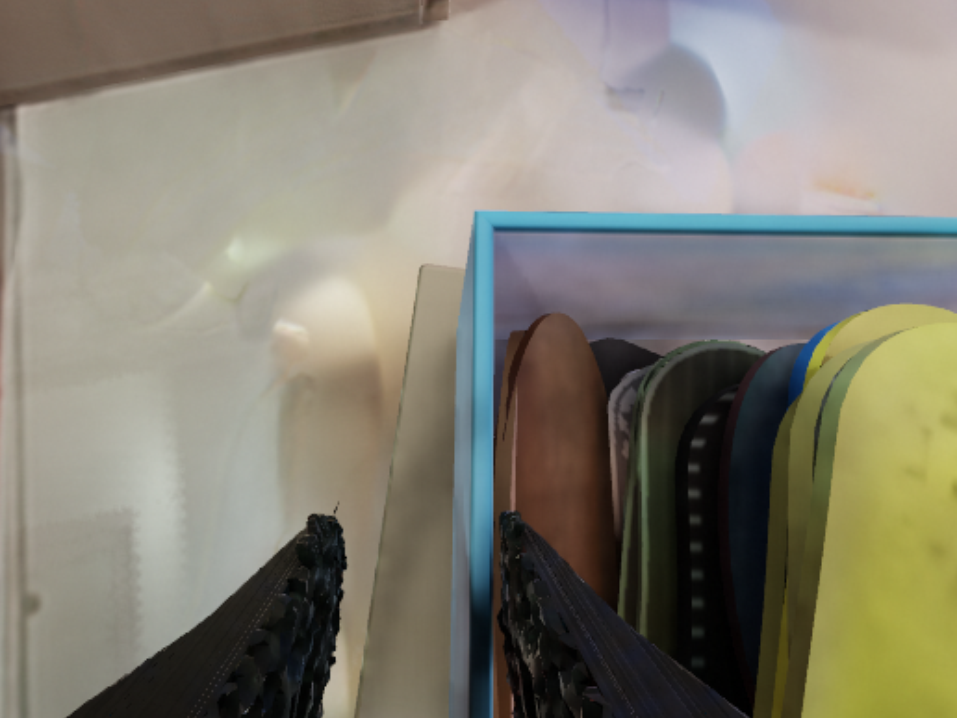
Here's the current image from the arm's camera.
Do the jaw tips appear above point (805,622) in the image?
Yes.

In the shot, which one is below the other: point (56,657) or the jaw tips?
In the shot, point (56,657) is below the jaw tips.

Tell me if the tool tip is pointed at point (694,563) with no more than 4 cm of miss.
no

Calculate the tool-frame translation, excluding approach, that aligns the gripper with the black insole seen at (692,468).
The alignment correction needed for the black insole seen at (692,468) in the gripper's frame is 7.5 cm to the right and 1.9 cm down.

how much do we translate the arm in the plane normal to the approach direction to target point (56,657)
Shift it 19.1 cm to the left and 19.0 cm down.

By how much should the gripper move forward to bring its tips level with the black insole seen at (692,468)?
5.0 cm forward.

